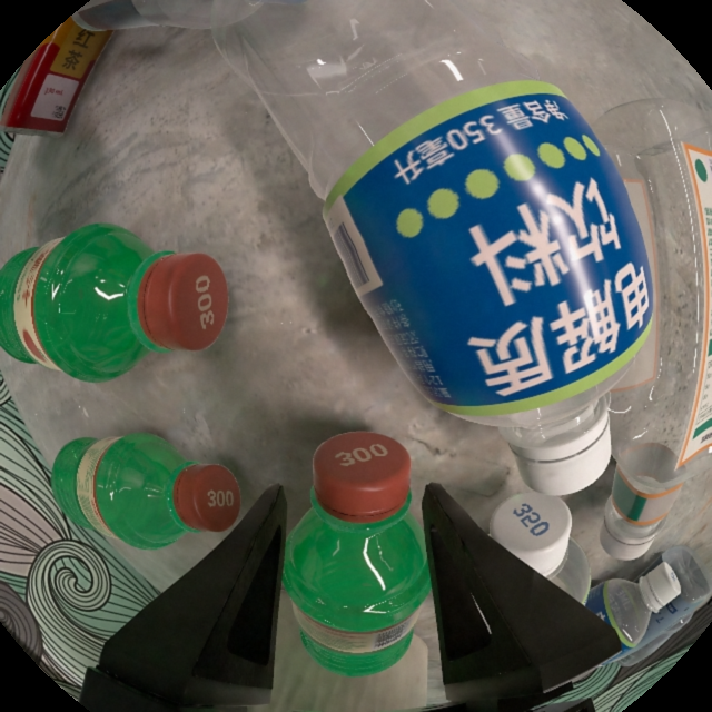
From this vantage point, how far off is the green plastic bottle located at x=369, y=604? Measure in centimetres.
~7.6 cm
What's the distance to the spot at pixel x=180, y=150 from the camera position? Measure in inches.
~3.8 in
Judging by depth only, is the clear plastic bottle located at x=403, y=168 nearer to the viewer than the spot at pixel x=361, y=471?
yes
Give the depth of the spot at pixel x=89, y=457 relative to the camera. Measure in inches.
~4.3 in
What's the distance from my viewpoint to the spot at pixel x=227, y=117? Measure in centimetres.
~8.9 cm
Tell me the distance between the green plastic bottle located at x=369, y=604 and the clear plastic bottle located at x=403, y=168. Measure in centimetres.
~11.3 cm
